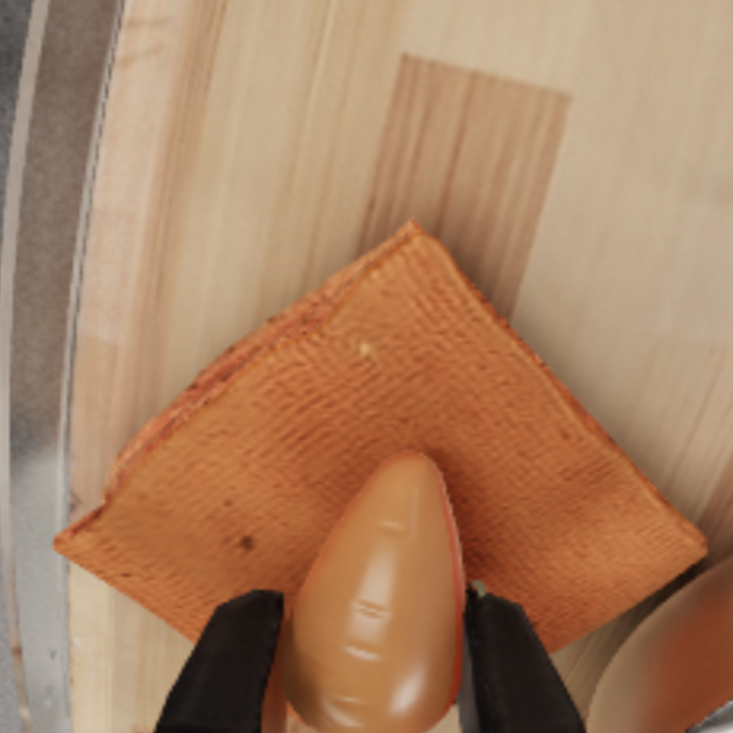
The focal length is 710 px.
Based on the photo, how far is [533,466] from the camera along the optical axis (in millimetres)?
130

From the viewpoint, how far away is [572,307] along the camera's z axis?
0.423ft

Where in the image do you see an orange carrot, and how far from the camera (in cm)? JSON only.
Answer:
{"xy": [380, 664], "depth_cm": 10.7}

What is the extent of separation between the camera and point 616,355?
13.4 centimetres

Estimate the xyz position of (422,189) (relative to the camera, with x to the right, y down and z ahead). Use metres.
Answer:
(0.010, -0.030, 0.119)

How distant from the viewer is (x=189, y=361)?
0.13 m

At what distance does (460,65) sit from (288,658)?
0.10 metres

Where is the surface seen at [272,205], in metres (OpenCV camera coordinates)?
(-0.016, -0.028, 0.120)

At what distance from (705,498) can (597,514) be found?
1.30 inches

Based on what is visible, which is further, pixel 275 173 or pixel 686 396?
pixel 686 396

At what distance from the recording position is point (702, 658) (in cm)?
13.0

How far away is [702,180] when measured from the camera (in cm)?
11.9

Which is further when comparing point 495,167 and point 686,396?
point 686,396

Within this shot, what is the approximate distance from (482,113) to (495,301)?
3.4 centimetres

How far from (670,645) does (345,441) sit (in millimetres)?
87

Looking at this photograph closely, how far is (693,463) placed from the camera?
0.478ft

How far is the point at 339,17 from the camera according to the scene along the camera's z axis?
0.349ft
